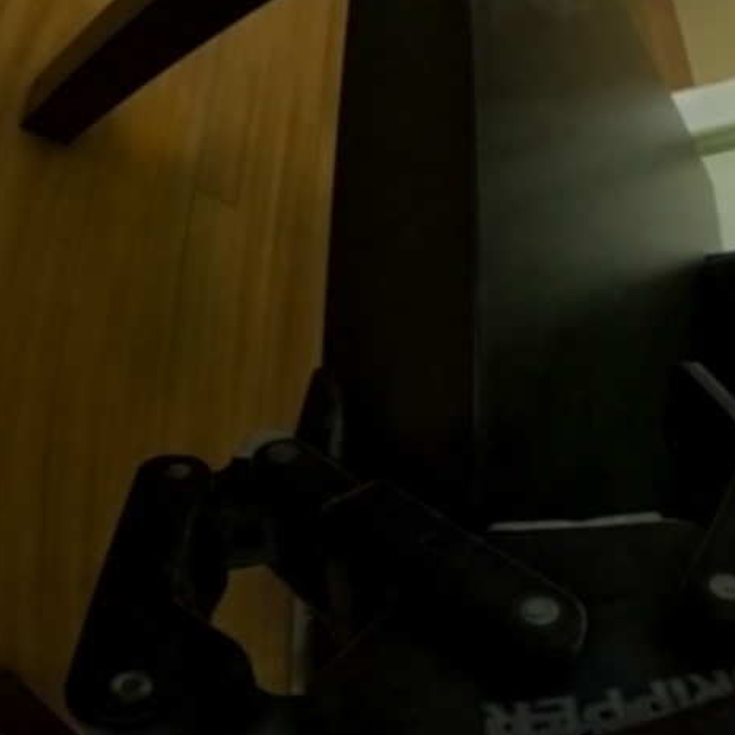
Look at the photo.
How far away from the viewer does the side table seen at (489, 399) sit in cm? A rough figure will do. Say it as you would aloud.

fourteen centimetres

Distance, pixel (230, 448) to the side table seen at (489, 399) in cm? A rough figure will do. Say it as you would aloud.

fifty-two centimetres

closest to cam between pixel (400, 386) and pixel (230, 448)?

pixel (400, 386)

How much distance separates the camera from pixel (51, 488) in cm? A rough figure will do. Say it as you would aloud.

forty-eight centimetres

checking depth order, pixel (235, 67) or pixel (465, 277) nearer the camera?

pixel (465, 277)

